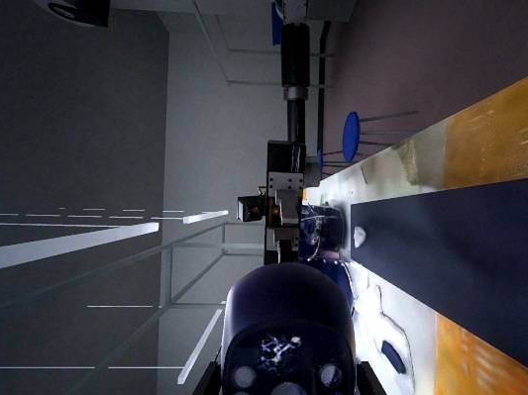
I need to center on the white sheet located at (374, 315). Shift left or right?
right
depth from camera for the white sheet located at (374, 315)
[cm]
32.0 cm or so.
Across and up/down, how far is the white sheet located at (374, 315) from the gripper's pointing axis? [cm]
Shift 11.4 cm right and 5.4 cm down.
